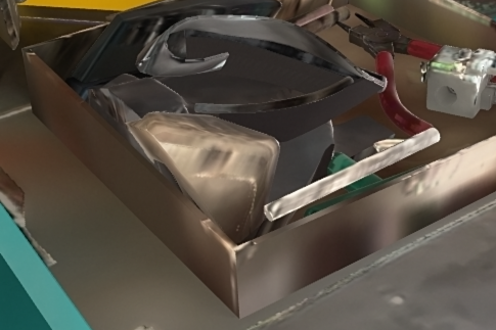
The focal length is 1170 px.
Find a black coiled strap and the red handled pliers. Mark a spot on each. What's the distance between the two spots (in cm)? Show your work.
Black coiled strap: pixel (284, 44), depth ≈ 68.8 cm
Red handled pliers: pixel (386, 35), depth ≈ 78.4 cm
Difference in the image plane ≈ 6.8 cm
Depth difference = 78.4 - 68.8 = 9.6 cm
Straight-line distance = √(difference in the image plane² + depth difference²) = √(6.8² + 9.6²) = 11.8 cm
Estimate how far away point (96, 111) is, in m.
0.649
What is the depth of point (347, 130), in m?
0.680
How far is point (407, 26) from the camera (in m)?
0.812
